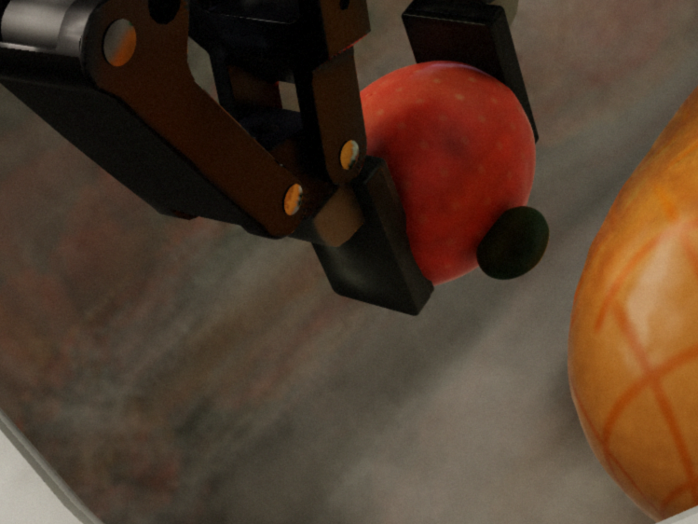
The surface at (x=515, y=187) appears at a camera distance of 26.7 cm.
The surface at (x=526, y=114) appears at a camera distance of 28.7 cm.
The surface at (x=37, y=142) appears at a camera distance of 32.6 cm.
The surface at (x=581, y=332) appears at a camera distance of 21.2 cm.
The surface at (x=102, y=232) appears at a camera distance of 34.4 cm.
